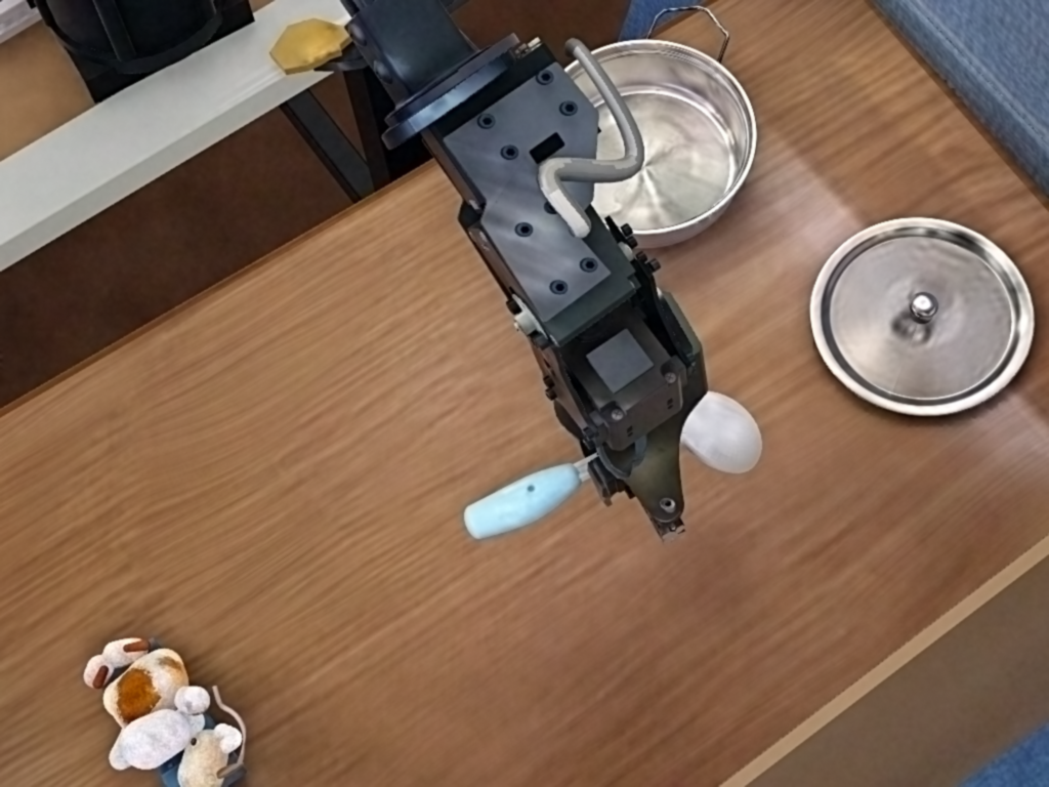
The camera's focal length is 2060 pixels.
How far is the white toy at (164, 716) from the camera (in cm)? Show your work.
Actual size: about 4.9 cm
Edges: (150, 769), (180, 656)
Apparent size = sqrt((180 - 150)^2 + (769 - 656)^2) = 117 px
Distance from the camera = focal length * actual size / apparent size = 2060 * 4.9 / 117 = 86.3 cm
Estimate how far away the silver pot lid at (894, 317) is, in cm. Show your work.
Actual size: about 9.9 cm
Edges: (809, 317), (1034, 317)
Apparent size = 1034 - 809 = 225 px
Distance from the camera = focal length * actual size / apparent size = 2060 * 9.9 / 225 = 90.6 cm
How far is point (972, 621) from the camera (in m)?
0.633
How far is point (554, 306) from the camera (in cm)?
65.6
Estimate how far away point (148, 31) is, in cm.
94.4
